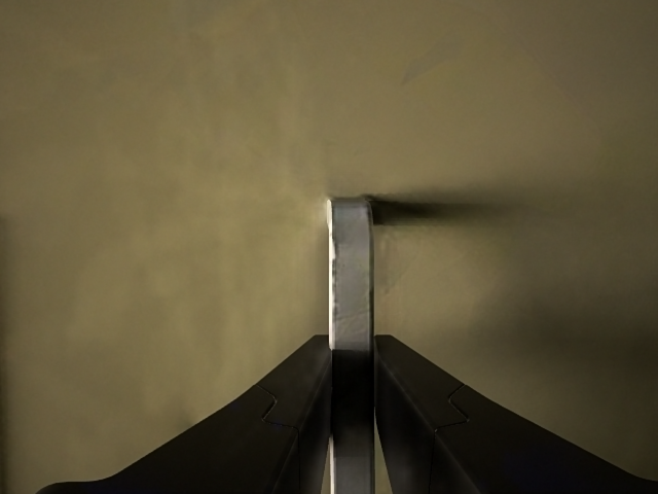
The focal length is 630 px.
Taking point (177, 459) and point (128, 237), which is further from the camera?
point (128, 237)

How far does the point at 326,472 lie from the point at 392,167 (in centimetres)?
8.0

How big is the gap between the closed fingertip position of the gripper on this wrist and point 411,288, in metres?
0.026

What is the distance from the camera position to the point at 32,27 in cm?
15.2

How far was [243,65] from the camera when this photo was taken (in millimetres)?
154

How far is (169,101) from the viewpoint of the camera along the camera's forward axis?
15.4 cm

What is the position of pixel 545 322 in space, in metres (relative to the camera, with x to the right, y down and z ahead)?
(0.055, 0.019, 0.161)

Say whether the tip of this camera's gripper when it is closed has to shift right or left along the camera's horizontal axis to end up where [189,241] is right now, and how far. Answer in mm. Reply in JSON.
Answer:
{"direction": "left", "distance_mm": 41}

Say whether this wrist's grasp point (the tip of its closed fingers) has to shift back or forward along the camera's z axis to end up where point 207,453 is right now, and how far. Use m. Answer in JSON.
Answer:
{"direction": "back", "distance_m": 0.063}

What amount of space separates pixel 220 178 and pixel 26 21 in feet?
0.196

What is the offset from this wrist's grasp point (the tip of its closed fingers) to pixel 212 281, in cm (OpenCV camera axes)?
(-3.6, -1.4, 1.5)

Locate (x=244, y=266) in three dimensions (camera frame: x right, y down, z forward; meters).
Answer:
(-0.021, 0.005, 0.158)

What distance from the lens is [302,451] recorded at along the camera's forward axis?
9.3 centimetres

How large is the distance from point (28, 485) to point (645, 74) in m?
0.186

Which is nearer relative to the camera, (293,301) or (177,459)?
(177,459)

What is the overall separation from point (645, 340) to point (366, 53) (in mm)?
102

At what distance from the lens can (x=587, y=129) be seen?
0.158m

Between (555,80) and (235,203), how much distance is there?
3.36 inches

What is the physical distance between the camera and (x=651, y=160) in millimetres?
159

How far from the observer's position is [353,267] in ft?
0.419

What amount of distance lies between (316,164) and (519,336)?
0.068 metres

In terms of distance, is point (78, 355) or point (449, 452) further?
point (78, 355)

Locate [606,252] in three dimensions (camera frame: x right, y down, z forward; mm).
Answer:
(71, 1, 160)

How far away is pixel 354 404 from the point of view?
0.421 feet

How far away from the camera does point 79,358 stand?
0.158 meters
